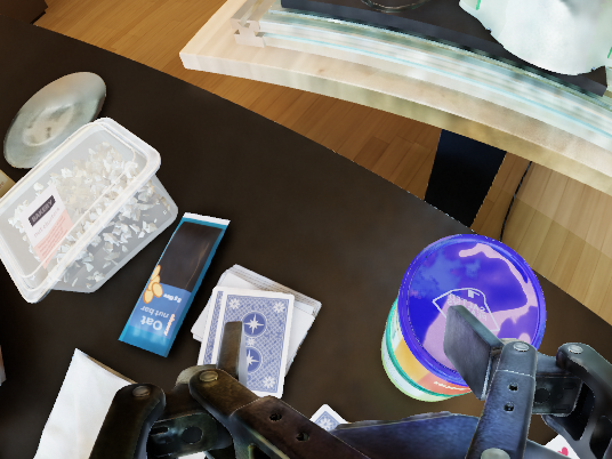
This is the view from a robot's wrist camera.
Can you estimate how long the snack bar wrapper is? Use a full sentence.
The estimated length of the snack bar wrapper is 137 millimetres.

